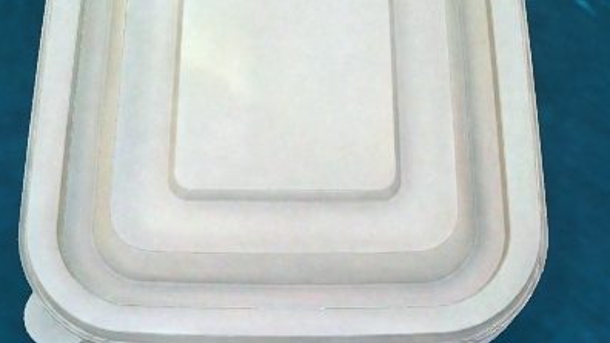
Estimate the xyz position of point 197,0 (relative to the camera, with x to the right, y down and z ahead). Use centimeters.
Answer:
(-2.8, -4.5, 22.6)

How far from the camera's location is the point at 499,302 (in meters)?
0.195

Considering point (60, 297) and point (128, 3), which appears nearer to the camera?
point (60, 297)

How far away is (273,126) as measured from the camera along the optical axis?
21.0 centimetres

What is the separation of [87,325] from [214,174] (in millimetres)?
46

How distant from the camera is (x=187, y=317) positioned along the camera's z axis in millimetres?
193

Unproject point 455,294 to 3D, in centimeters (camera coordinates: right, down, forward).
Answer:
(3.6, 2.9, 20.1)

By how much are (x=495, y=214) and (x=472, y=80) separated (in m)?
0.039

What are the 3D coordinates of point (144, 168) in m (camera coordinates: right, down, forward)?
(-0.039, -0.001, 0.209)

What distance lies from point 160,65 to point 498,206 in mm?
93

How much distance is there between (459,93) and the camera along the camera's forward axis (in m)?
0.221

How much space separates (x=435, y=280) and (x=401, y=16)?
0.072 metres

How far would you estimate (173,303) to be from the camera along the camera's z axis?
0.198 meters

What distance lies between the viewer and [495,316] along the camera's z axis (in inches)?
7.65

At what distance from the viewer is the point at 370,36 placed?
0.727ft

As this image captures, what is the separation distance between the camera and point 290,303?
0.198 meters

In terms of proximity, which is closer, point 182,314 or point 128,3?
point 182,314

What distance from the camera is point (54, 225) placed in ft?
0.666

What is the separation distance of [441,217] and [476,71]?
4.6 cm

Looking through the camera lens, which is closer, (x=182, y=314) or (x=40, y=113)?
(x=182, y=314)
